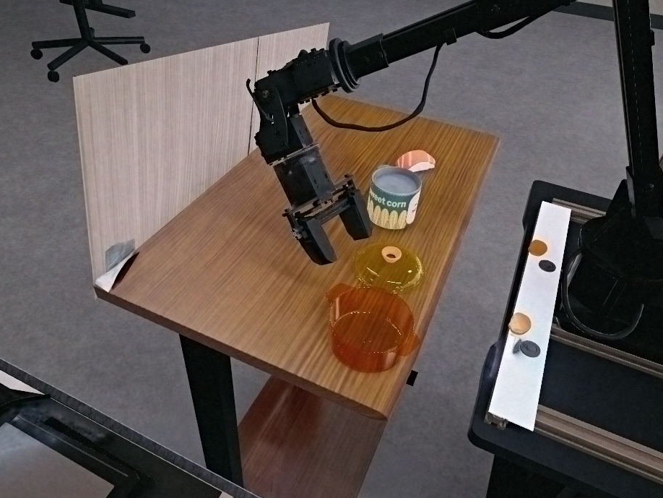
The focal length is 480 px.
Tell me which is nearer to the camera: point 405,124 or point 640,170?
point 640,170

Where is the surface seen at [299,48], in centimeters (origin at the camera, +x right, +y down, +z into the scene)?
(-5.4, -33.2, 80.0)

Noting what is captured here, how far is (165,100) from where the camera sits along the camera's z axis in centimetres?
54.2

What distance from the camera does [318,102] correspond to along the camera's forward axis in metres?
0.91

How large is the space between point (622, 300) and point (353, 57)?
0.37m

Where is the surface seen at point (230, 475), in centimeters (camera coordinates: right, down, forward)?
(-17.4, 39.0, 82.6)

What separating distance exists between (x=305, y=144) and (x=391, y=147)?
1.169ft

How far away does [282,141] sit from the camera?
0.47 m

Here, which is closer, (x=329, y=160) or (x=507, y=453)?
(x=507, y=453)

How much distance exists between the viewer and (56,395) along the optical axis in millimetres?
408

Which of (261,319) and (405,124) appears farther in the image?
(405,124)

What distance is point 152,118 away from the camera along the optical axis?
0.53 metres

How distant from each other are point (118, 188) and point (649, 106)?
20.24 inches

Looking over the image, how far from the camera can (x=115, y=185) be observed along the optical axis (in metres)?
0.51

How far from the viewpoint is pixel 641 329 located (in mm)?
517

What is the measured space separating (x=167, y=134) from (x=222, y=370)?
0.31 m

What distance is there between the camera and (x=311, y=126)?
0.84 metres

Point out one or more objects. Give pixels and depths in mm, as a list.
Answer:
- orange salmon sushi [421, 158]: 735 mm
- clear yellow pot lid [371, 262]: 564 mm
- clear orange pot [377, 312]: 521 mm
